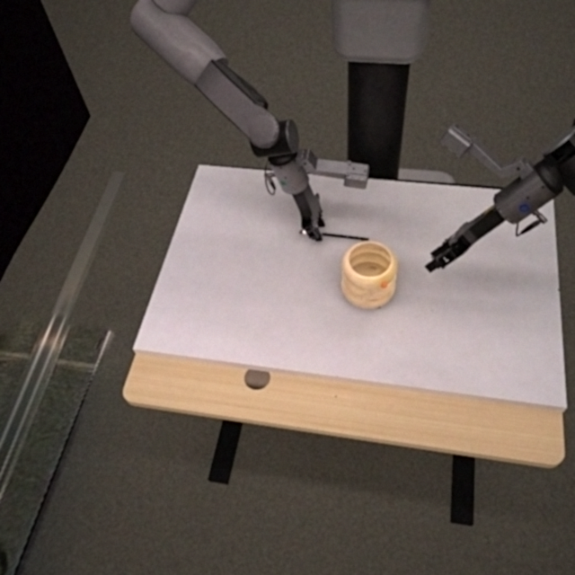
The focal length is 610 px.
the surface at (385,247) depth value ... 1158 mm.
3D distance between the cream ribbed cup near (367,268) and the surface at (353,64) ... 414 mm.
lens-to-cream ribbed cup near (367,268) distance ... 1247 mm.
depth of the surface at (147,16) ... 1108 mm.
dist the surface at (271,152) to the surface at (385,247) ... 278 mm.
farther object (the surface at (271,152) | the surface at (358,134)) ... The surface at (358,134).
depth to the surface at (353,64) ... 1242 mm.
